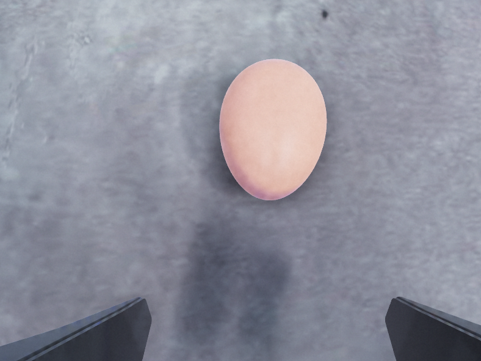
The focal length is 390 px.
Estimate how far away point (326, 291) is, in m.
0.165
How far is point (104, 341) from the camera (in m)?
0.088
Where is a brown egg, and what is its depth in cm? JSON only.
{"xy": [287, 101], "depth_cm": 13.5}
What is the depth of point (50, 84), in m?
0.181
